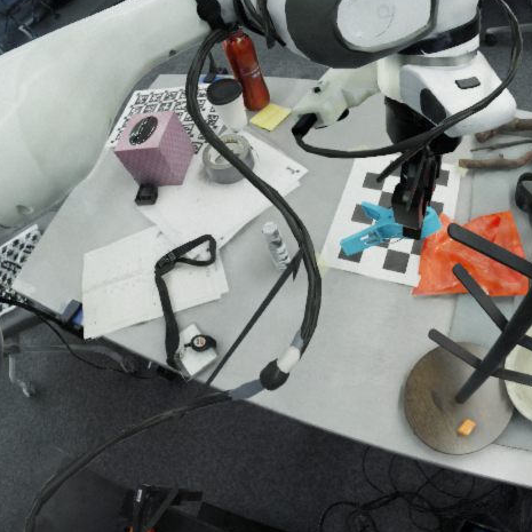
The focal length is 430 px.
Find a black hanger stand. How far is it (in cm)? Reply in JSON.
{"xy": [429, 391], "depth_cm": 56.2}
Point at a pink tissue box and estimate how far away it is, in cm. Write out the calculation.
Pixel: (168, 150)
Edge pixels: (152, 112), (156, 181)
Size in pixels = √((156 − 152)² + (181 − 112)²) = 69 px
True size ≈ 15.3 cm
Depth = focal length × true size ÷ size in pixels = 430 × 15.3 ÷ 69 = 95.3 cm
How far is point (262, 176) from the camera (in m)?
0.886
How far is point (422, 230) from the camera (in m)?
0.455
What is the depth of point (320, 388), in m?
0.632
